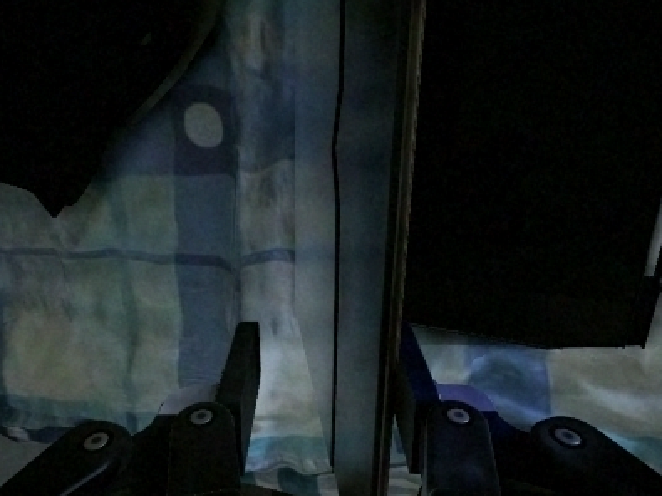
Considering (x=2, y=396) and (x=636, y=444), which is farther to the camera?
(x=2, y=396)

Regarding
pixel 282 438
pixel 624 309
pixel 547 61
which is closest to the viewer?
pixel 547 61

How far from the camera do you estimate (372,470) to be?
12.1cm

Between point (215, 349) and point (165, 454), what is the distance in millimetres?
331

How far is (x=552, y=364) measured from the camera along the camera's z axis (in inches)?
12.22

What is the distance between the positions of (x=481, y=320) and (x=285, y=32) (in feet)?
0.81

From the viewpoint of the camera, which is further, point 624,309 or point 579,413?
point 579,413

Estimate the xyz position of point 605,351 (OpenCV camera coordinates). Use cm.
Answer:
(18.3, 6.9, 29.4)

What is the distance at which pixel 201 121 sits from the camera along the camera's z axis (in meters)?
0.34

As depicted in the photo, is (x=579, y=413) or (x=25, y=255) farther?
(x=25, y=255)

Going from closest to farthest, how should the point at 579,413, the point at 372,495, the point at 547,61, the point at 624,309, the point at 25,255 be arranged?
1. the point at 372,495
2. the point at 547,61
3. the point at 624,309
4. the point at 579,413
5. the point at 25,255

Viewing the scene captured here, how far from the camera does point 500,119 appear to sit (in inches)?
10.91

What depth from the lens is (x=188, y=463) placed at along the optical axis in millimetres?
72

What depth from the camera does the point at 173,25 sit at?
0.28 metres

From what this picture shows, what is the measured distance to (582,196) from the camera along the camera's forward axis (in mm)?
276

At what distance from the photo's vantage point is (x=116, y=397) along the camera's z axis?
0.44 metres

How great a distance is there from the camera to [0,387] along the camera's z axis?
477 mm

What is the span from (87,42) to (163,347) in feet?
0.87

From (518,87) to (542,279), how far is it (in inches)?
4.96

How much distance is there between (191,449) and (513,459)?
0.06m

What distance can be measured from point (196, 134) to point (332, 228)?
0.22 meters

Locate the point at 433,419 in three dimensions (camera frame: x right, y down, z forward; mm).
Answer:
(20, 34, 86)

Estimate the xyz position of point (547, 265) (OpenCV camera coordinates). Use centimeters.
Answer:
(14.4, 1.2, 29.2)
